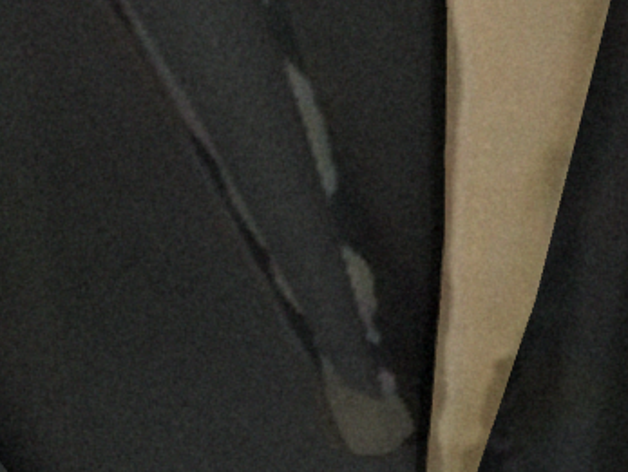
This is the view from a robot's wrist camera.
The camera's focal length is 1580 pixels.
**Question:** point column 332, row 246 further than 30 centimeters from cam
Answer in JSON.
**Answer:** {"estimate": false}

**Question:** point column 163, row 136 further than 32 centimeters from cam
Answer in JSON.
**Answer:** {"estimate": false}

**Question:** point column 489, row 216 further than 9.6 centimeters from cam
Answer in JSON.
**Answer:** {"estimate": true}

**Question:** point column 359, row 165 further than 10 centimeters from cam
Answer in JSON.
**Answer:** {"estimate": true}

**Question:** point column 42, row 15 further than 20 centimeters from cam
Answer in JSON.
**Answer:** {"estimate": false}

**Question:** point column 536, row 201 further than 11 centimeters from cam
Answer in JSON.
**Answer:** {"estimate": true}

